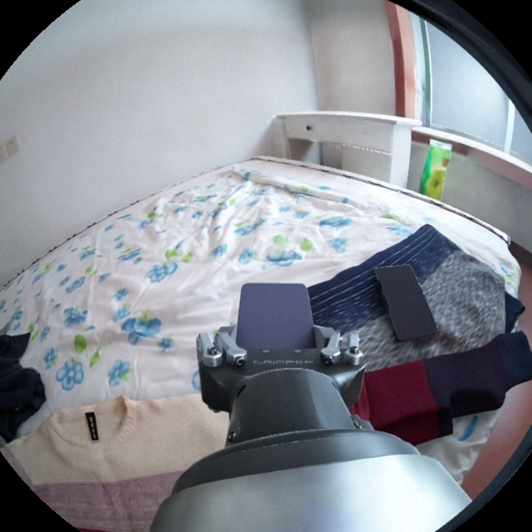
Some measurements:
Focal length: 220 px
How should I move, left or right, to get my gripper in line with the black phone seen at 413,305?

Right

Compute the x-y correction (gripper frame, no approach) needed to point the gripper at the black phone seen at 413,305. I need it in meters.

0.256 m to the right, then 0.011 m down

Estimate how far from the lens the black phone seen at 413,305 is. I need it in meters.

0.336 m

